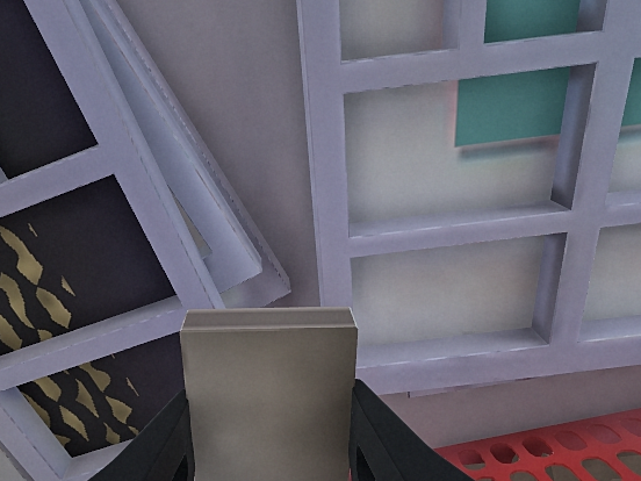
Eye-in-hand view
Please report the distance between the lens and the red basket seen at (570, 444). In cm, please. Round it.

28

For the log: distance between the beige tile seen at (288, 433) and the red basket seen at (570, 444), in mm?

250

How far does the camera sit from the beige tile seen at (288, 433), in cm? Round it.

10

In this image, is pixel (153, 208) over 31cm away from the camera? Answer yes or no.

no

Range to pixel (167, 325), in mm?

174

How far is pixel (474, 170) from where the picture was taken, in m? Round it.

0.20

